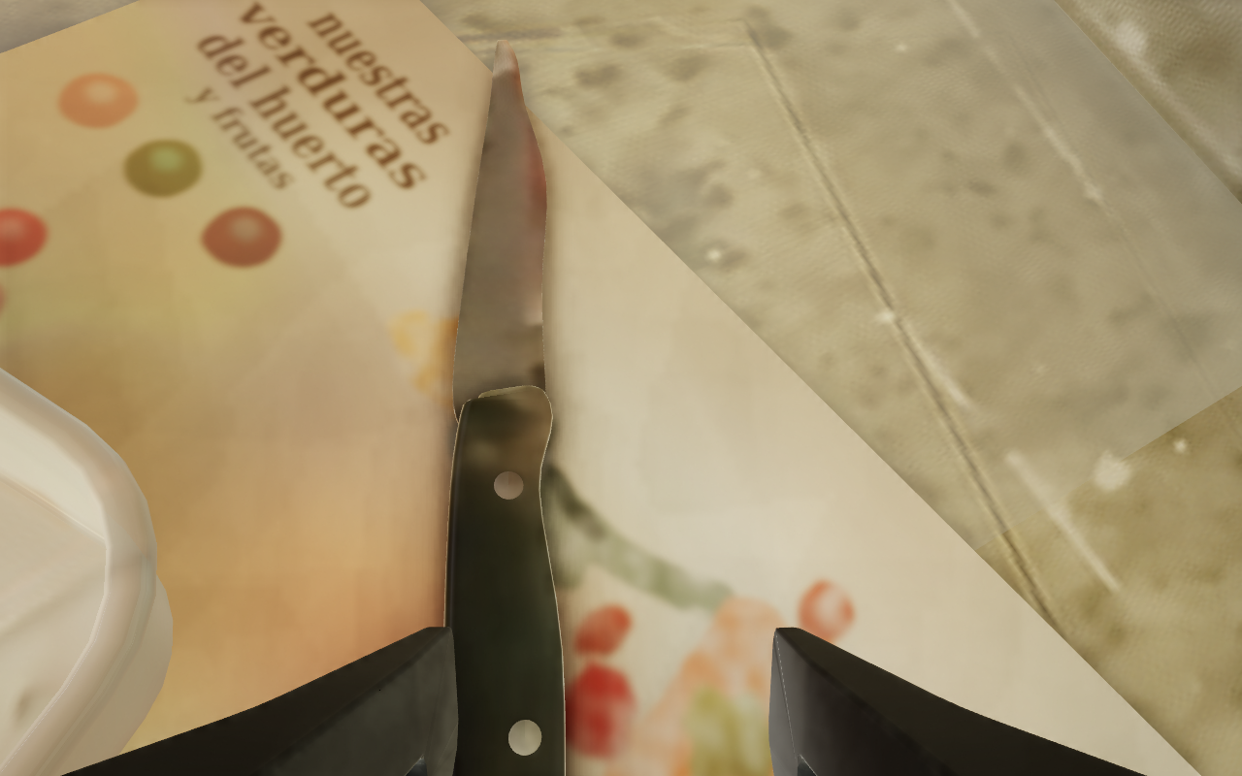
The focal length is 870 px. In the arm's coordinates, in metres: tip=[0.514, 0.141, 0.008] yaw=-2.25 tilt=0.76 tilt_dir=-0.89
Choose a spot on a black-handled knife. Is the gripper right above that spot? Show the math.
Black-handled knife: pixel (515, 698)
Spot straight below the gripper: (554, 724)
Offset right in the image: about -0.006 m
Offset up in the image: about 0.004 m
Image right, in the arm's axes = (cos(yaw), sin(yaw)) = (cos(-2.25), sin(-2.25)) = (-0.628, -0.778)
Image up, in the arm's axes = (-sin(yaw), cos(yaw)) = (0.778, -0.628)
Move = offset right * image right + offset up * image up = -0.006 * (-0.628, -0.778) + 0.004 * (0.778, -0.628) = (0.007, 0.002) m
Target = tip + move = (0.514, 0.141) + (0.007, 0.002) = (0.521, 0.143) m
Length of the move = sqrt(0.007^2 + 0.002^2) = 0.007 m
Lined up (within 0.02 m)? 0.007 < 0.02, so yes
